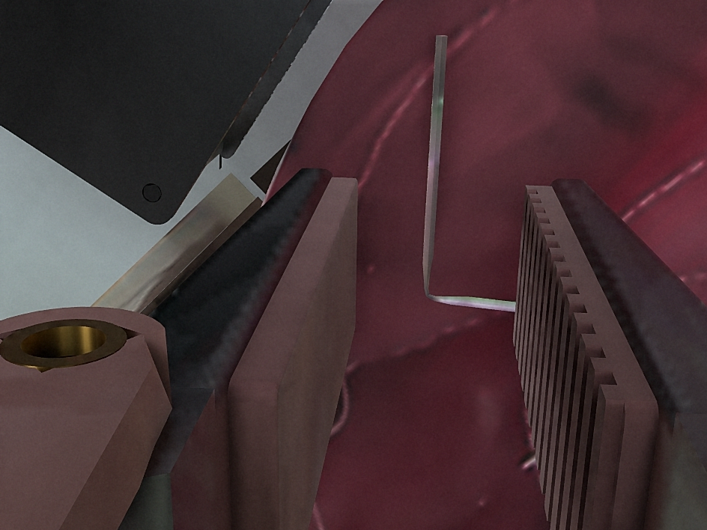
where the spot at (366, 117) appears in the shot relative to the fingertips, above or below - Above.
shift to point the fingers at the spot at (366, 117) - 0.01 m to the left, 0.01 m up.
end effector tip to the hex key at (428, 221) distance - 0.04 m.
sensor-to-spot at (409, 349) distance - 0.15 m.
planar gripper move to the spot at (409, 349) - 0.00 m to the left, 0.03 m down.
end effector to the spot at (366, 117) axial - 0.04 m.
